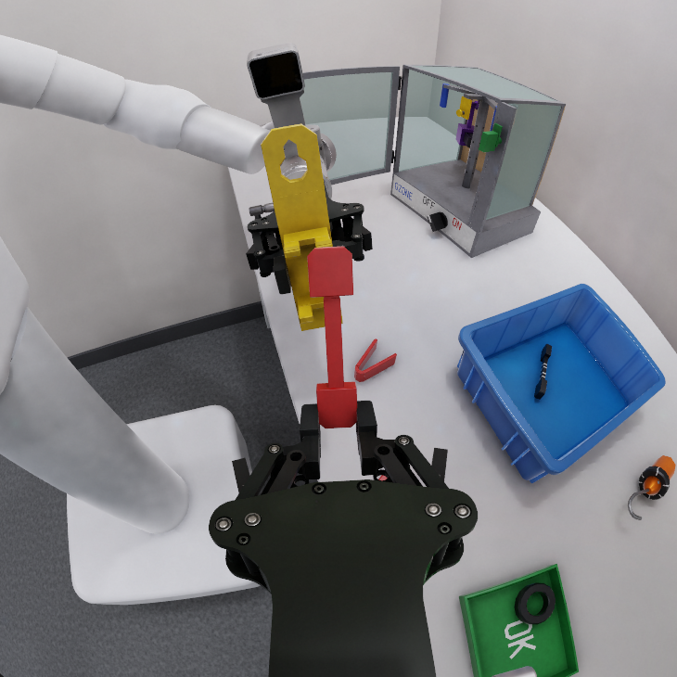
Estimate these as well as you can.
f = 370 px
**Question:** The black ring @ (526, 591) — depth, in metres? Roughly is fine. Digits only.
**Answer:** 0.26

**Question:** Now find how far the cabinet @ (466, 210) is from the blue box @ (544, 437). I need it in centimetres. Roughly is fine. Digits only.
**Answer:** 37

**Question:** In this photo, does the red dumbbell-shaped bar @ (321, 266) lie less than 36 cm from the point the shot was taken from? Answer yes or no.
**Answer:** Yes.

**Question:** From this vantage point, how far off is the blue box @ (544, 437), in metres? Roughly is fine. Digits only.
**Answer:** 0.37

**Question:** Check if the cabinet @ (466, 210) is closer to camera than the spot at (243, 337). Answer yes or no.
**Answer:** Yes.

